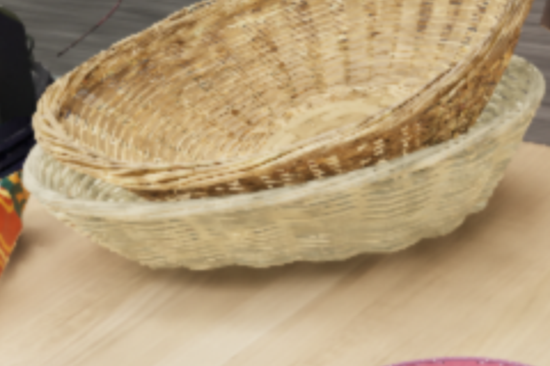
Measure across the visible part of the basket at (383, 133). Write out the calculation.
True size ≈ 21.1 cm
Opposite edges: (42, 148), (529, 9)
Apparent size = sqrt((529 - 42)^2 + (148 - 9)^2) = 506 px
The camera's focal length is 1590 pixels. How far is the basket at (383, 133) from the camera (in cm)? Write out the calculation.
Distance from the camera = focal length * true size / apparent size = 1590 * 21.1 / 506 = 66.3 cm
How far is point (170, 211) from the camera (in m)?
0.637
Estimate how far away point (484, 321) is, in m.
0.626
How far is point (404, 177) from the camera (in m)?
0.644
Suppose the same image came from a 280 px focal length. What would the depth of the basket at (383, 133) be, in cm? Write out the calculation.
Distance from the camera = focal length * true size / apparent size = 280 * 21.1 / 506 = 11.7 cm
